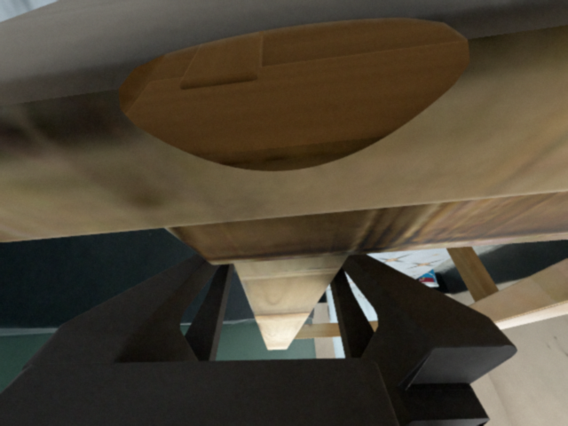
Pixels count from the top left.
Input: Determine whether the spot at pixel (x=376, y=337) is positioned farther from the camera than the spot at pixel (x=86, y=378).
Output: yes
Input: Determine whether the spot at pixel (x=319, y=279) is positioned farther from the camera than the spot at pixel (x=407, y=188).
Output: yes
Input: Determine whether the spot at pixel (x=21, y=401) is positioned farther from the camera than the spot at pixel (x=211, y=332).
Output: no
